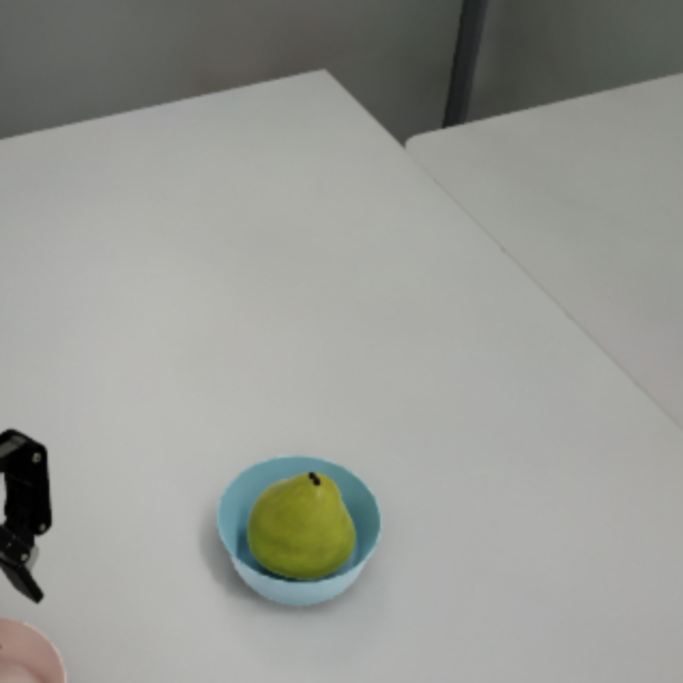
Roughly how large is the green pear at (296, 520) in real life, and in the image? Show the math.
Actual span: about 7.6 cm
Endpoints: (282, 479), (315, 577)
Apparent span = sqrt((315 - 282)^2 + (577 - 479)^2) = 103 px
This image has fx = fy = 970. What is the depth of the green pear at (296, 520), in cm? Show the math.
Distance = focal length * actual span / apparent span = 970 * 7.6 / 103 = 71.6 cm
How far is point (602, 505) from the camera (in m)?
0.758
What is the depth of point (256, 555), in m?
0.705
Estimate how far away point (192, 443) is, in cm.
82.4
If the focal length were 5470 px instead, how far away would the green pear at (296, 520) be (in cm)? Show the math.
Distance = focal length * actual span / apparent span = 5470 * 7.6 / 103 = 403.6 cm
